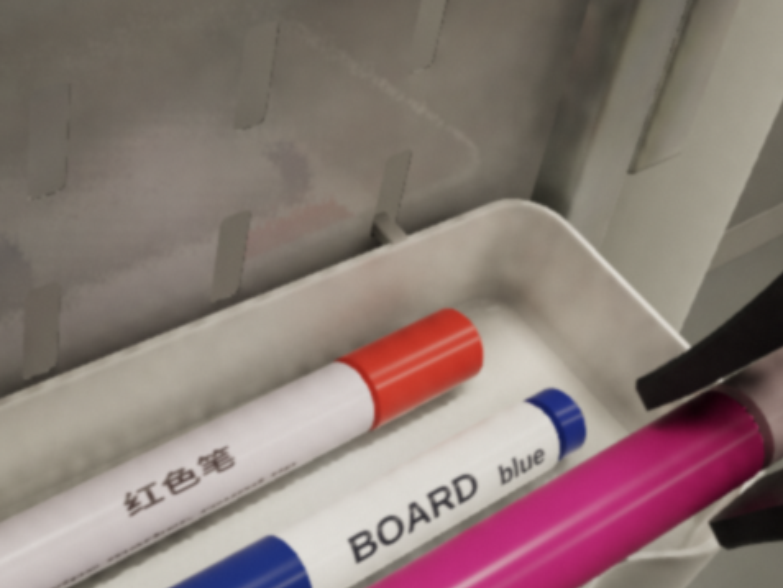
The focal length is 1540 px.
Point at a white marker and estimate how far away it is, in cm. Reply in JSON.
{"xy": [207, 459], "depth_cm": 27.9}
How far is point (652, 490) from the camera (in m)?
0.221
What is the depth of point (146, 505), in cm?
27.0
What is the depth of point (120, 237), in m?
0.262
